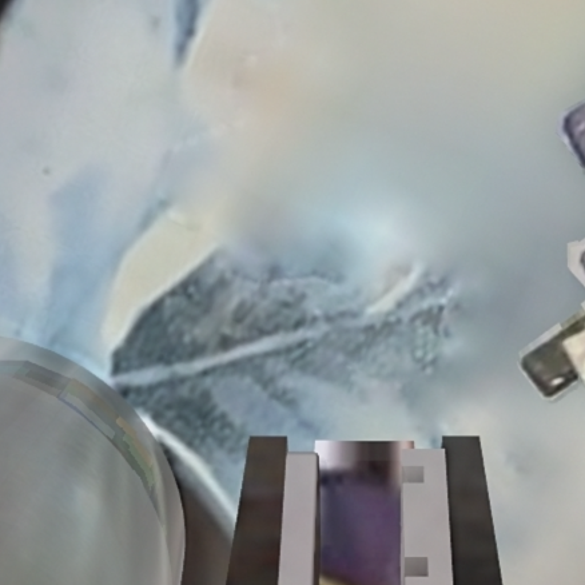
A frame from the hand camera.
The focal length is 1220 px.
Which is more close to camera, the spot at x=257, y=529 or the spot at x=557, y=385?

spot at x=257, y=529

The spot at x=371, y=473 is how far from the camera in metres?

0.117

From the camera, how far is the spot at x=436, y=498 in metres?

0.109

